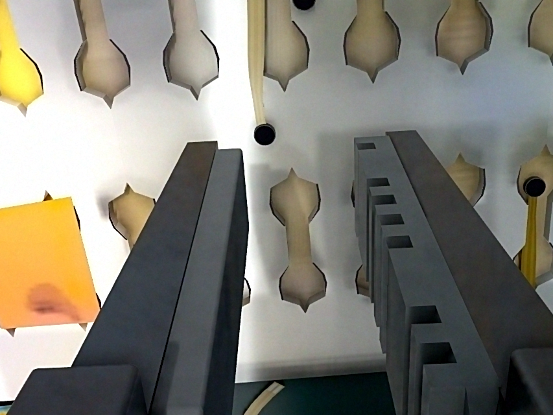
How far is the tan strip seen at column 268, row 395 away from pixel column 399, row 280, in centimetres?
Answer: ~11.0 centimetres
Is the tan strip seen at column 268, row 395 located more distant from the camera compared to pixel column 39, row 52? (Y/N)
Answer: Y
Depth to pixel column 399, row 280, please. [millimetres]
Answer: ~47 millimetres
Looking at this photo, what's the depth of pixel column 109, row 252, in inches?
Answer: ~4.9 inches
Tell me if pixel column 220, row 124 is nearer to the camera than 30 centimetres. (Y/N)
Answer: Y
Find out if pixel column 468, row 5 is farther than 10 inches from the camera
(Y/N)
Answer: N
